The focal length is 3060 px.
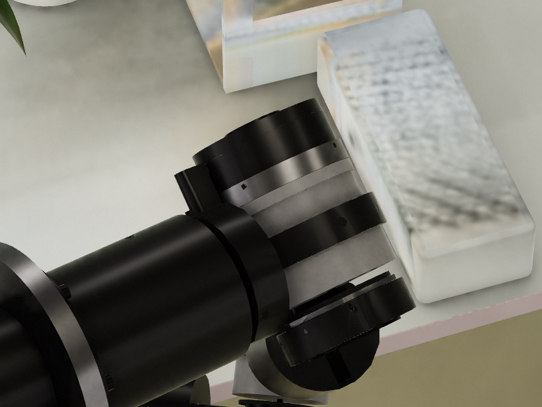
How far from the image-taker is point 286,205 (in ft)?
6.559

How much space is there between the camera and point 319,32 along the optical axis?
9.416ft

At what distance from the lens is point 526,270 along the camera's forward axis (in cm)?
273.8

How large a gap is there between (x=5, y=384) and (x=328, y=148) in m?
0.284

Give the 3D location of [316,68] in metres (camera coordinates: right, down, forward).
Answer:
(0.043, -0.128, 2.907)

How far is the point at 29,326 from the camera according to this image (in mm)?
1894

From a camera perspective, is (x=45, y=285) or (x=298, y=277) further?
(x=298, y=277)

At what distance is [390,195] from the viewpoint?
2.727 metres

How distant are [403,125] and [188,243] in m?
0.840

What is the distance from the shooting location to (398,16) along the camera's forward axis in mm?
2863

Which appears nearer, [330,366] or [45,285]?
[45,285]

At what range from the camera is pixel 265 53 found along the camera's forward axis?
2867mm

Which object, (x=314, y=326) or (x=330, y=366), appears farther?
(x=330, y=366)

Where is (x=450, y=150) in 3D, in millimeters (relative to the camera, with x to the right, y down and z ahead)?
(162, -47, 2756)

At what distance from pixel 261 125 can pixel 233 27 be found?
834 millimetres

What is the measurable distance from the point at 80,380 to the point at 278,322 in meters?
0.182

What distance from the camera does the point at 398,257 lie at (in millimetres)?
2758
